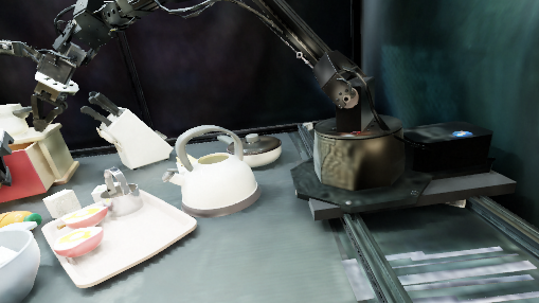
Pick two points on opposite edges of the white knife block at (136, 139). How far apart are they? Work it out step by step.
Actual size ≈ 10.2 cm
Edge pixels: (120, 158), (148, 126)
Size in pixels = √((148 - 120)² + (158 - 126)²) = 43 px
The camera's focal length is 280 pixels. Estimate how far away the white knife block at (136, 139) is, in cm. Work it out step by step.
Depth = focal length × actual size / size in pixels = 280 × 10.2 / 43 = 66.4 cm
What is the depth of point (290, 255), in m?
0.33
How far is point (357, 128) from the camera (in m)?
0.36
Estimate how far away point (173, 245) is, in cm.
36.8
